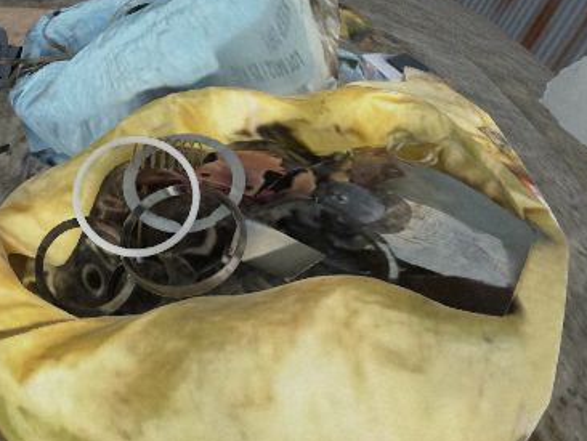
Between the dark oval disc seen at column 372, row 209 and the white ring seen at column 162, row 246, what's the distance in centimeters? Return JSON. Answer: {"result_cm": 15.9}
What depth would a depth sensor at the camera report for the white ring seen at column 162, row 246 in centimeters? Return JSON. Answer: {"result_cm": 21.2}
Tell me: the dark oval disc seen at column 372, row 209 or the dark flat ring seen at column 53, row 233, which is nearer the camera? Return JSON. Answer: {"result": "dark flat ring"}
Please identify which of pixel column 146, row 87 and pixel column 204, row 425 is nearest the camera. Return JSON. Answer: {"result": "pixel column 204, row 425"}
